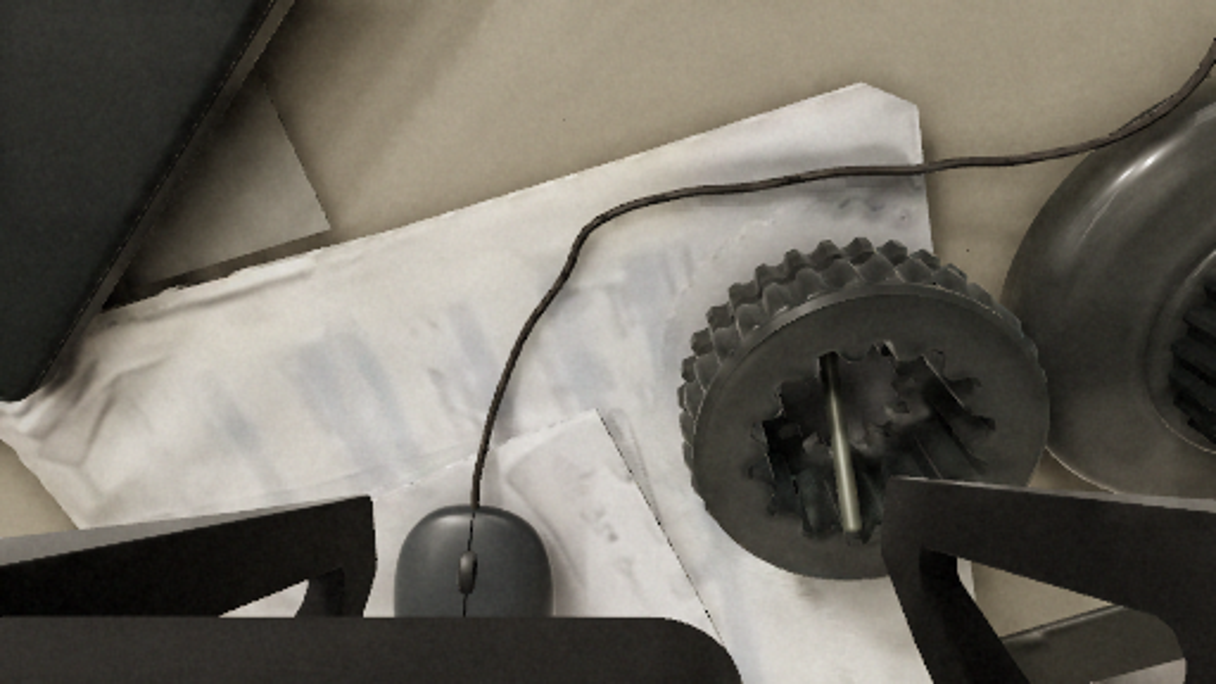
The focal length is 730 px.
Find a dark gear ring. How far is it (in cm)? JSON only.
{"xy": [782, 326], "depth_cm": 18.0}
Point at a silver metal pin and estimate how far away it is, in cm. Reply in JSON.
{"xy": [834, 388], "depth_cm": 20.9}
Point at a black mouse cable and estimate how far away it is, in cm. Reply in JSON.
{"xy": [592, 224], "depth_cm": 20.5}
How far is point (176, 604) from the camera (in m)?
0.070
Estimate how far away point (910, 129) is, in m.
0.193
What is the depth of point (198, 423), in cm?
24.1
